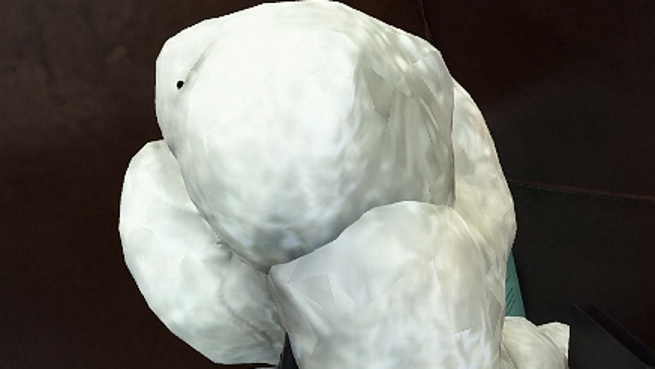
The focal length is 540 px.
Measure the spot at (384, 221) to the spot at (508, 66), straight line. Answer in meters. 0.244m
In this picture, how far from the camera is the spot at (508, 66) (meters)? 0.321m
Let me know the depth of the spot at (384, 221). Answer in meters. 0.111m
distance camera the spot at (203, 258)
Answer in meters. 0.146m
What's the depth of the spot at (381, 90) in this frame (meters)? 0.113m
Determine the additional camera distance of the spot at (260, 267) over the spot at (282, 141). Answer in meters. 0.020m
